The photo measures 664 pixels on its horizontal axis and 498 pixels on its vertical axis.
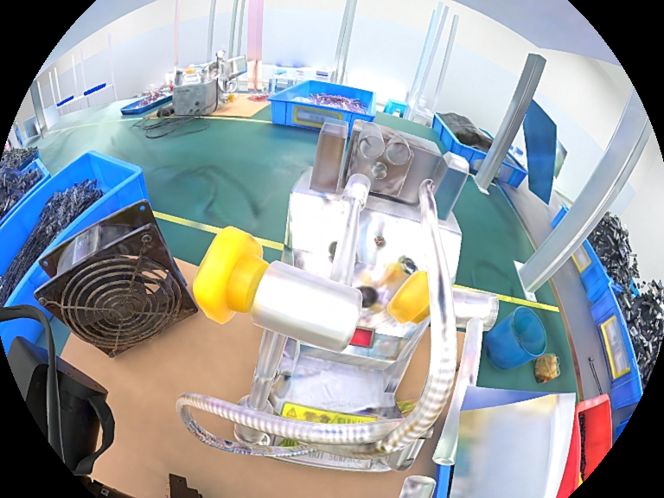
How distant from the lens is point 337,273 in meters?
0.090

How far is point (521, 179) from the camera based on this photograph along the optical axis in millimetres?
562

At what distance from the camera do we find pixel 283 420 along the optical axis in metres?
0.061

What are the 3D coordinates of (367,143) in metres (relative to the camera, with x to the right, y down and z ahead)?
(0.025, -0.073, 0.150)

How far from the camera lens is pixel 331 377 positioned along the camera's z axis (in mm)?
180

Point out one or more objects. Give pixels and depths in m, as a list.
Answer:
- black cooling fan (83, 298): 0.117 m
- sponge (545, 362): 0.199 m

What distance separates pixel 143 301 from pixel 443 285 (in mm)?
219

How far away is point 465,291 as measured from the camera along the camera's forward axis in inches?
4.45

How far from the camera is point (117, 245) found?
0.111 m

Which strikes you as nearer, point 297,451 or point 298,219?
point 297,451

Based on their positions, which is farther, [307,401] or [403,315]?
[307,401]

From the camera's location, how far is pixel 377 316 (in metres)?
0.171

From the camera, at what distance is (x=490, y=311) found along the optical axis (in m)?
0.102

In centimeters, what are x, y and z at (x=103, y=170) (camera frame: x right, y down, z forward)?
(-43.7, -14.9, 28.2)

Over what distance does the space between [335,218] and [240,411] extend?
5.65 inches

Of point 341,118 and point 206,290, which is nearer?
point 206,290

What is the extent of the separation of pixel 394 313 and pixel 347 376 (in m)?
0.090

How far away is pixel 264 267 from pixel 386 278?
0.348ft
